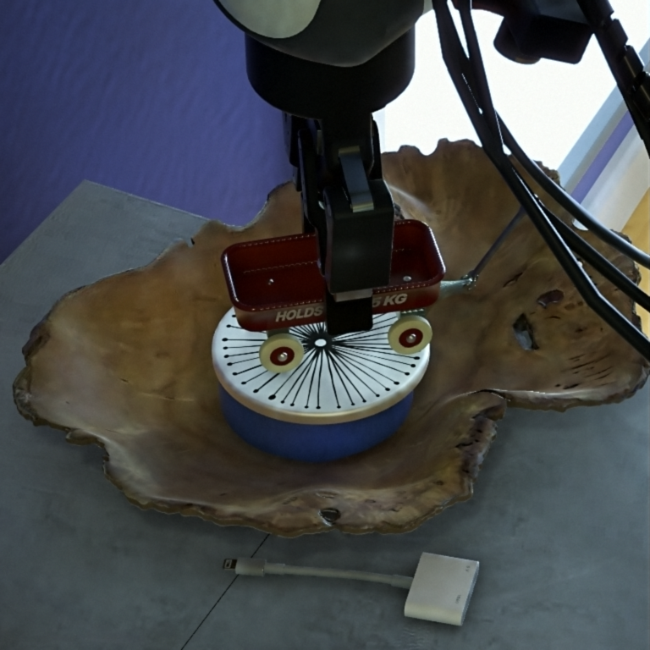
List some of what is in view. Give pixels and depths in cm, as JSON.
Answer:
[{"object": "red toy wagon", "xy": [283, 274], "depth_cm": 122.8}, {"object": "white small adapter", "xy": [437, 587], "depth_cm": 117.1}]

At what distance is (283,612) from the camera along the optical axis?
117.4cm

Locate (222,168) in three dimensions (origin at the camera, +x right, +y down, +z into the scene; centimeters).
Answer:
(-6.6, -10.1, 167.8)

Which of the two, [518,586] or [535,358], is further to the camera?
[535,358]

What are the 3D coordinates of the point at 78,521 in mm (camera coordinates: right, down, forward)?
(-116, 92, 1221)

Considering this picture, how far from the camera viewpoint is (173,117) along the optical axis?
1589 mm

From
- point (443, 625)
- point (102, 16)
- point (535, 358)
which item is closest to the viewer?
point (443, 625)

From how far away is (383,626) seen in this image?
116.6cm

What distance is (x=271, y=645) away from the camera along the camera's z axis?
115.9 cm

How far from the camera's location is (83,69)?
1.462 meters

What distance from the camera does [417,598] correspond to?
1166 mm

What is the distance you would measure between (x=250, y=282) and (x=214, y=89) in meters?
0.428

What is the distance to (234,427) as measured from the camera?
4.078 ft

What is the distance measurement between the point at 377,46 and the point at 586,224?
98mm

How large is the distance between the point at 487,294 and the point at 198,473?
189 millimetres

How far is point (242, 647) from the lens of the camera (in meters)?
1.159

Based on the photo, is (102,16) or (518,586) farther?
(102,16)

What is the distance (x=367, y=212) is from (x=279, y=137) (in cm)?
65.3
